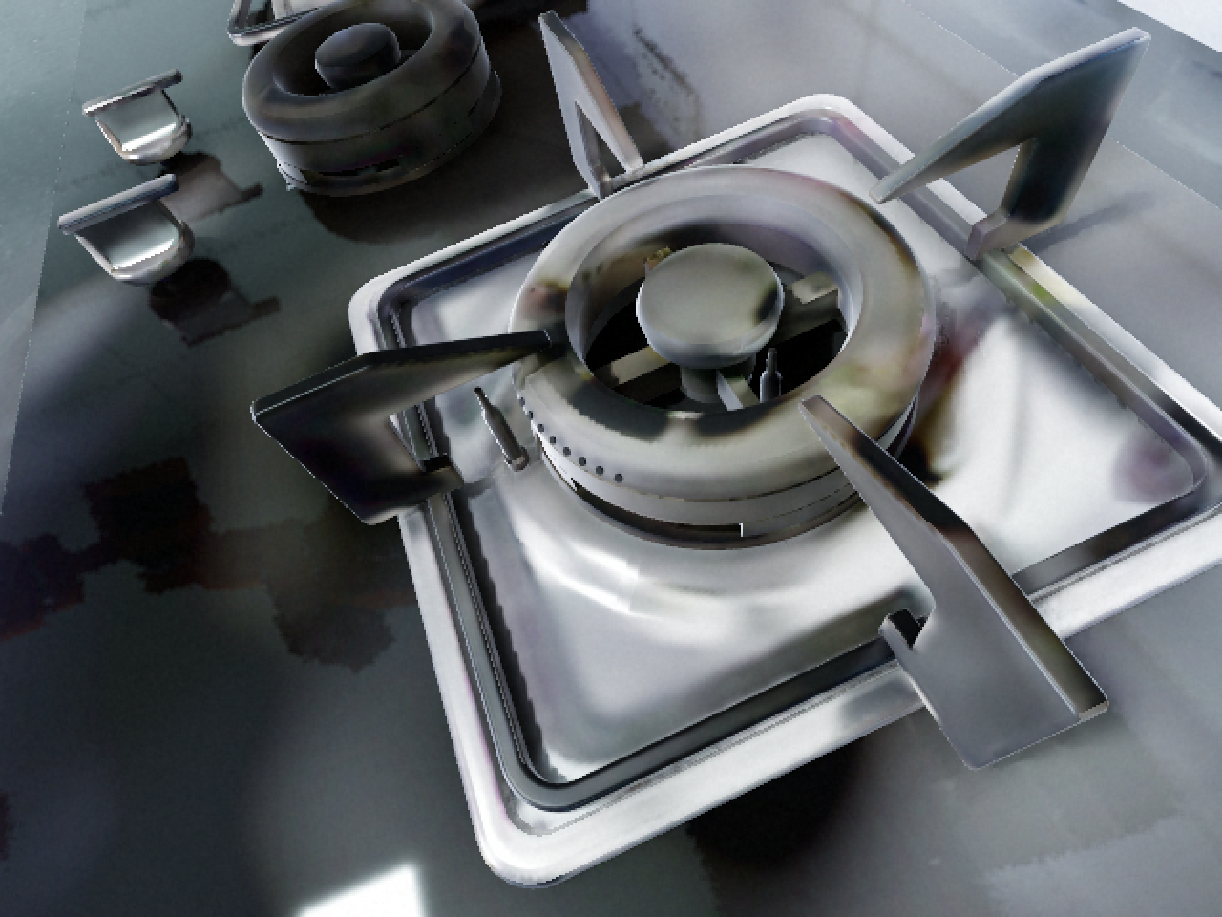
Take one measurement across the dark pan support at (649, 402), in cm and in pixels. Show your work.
Real span: about 21.0 cm
Opposite edges: (277, 443), (1118, 352)
Span in pixels = sqrt((1118 - 277)^2 + (443 - 352)^2) = 846 px
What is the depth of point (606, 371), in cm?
17.6
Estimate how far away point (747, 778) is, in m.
0.14
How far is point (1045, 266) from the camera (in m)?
0.19
